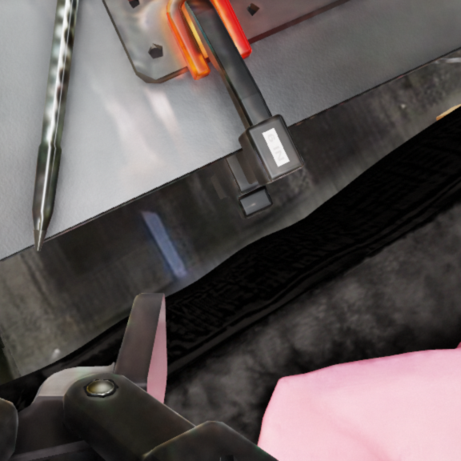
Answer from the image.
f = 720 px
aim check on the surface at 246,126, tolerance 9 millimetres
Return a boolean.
false
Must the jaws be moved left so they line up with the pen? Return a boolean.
true
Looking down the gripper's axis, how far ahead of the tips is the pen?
The pen lies ahead of the gripper tips, along the gripper axis, by 193 millimetres.
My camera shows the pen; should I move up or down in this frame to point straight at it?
In the camera picture, the jaws need to travel toward the pen by going up.
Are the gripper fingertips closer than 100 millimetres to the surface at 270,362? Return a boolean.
false
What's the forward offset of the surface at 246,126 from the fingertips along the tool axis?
Only counting the approach direction, the surface at 246,126 is forward of the fingertip plane by 164 millimetres.
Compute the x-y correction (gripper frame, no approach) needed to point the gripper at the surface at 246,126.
To center the surface at 246,126 on the tool axis, the gripper moves 19 millimetres to the left and 10 millimetres up.
